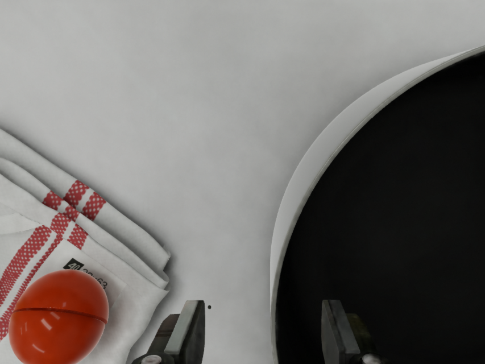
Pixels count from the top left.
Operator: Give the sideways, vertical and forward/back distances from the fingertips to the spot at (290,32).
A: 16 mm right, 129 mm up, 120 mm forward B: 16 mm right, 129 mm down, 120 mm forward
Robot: A
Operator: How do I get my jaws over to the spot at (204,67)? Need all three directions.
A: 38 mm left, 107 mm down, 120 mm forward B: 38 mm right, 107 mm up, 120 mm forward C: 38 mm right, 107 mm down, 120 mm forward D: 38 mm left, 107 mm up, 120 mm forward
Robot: D
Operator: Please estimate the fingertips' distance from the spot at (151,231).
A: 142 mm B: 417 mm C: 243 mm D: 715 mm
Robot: A
